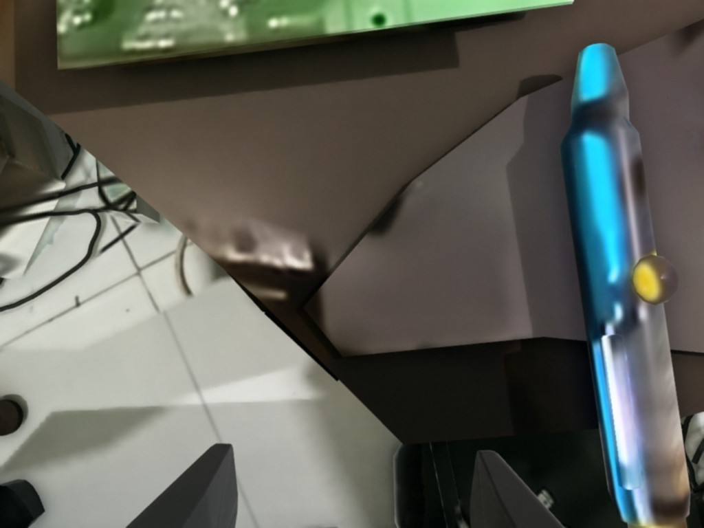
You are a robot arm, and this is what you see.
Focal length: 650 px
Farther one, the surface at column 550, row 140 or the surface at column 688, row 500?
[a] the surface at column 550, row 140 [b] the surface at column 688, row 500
a

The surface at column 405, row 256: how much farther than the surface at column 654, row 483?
3 centimeters.

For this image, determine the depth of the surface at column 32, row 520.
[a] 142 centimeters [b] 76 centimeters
b

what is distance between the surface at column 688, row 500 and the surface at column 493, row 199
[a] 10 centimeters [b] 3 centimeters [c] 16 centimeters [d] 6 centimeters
a

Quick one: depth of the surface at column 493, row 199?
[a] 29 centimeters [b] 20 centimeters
b

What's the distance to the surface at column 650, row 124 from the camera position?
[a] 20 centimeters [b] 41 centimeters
a

